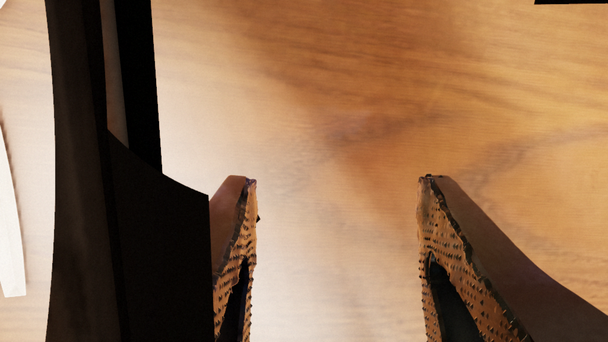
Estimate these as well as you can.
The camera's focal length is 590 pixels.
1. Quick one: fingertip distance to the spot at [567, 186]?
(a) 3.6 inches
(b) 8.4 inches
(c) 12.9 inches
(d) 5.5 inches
b
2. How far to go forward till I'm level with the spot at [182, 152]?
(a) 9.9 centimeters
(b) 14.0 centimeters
a
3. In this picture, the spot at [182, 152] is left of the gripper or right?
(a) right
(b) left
b
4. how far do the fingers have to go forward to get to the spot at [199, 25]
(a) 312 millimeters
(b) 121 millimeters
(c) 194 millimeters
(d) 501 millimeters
b
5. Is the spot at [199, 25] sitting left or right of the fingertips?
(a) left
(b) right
a
